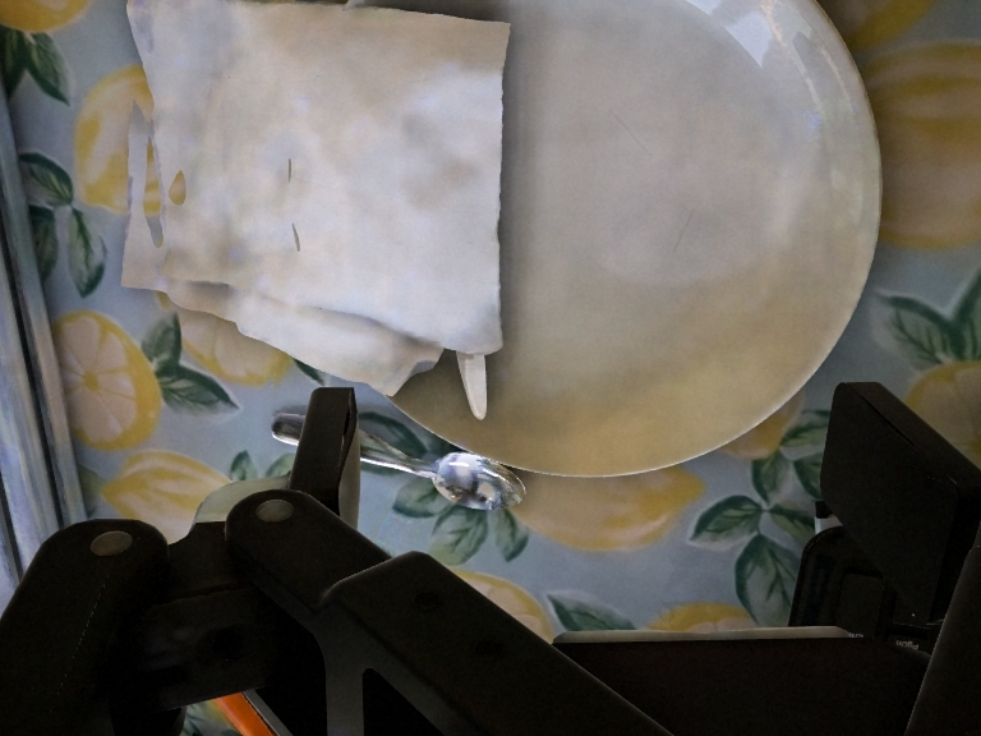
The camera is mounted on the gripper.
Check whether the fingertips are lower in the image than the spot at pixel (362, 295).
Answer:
Yes
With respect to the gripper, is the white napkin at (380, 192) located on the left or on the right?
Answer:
Left
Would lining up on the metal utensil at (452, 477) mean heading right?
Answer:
No
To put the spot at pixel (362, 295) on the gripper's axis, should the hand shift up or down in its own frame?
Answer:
Down
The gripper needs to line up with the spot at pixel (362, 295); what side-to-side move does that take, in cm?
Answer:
5.0 centimeters left
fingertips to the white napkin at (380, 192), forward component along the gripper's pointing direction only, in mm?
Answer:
Around 209 millimeters
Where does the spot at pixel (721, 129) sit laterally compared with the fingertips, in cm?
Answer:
8.1 centimeters right
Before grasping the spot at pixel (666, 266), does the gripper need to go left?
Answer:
No
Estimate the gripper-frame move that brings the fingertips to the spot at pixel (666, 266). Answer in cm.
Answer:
6.8 centimeters right / 3.3 centimeters down / 19.9 centimeters forward
